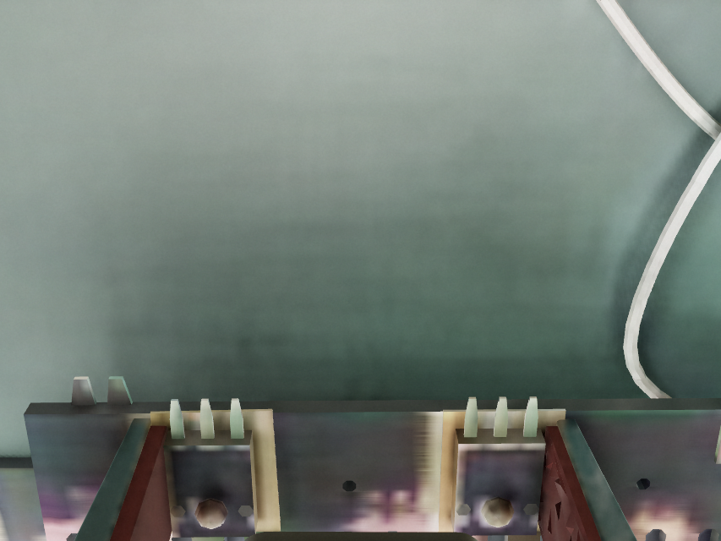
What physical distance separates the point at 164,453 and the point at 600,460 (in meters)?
0.082

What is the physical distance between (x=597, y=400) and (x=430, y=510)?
3.9 cm

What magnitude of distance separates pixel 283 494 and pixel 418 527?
0.091 feet

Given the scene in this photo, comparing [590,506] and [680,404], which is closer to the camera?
[590,506]

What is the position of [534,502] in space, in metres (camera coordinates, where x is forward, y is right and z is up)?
(0.165, 0.033, -0.043)

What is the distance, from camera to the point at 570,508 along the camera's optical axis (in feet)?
0.475

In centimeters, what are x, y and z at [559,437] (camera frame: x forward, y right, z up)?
(16.0, 3.6, -3.0)

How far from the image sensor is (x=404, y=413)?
0.163 m

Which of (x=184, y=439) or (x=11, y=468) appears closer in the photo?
(x=184, y=439)

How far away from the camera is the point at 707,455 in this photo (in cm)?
16.8

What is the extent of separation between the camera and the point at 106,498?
0.465ft

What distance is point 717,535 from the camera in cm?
17.7

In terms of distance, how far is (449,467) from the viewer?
0.550 feet

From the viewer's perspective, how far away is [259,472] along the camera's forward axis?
0.167m

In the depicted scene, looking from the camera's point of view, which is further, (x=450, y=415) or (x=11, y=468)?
(x=11, y=468)

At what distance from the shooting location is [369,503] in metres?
0.172

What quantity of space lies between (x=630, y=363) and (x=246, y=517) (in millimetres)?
88
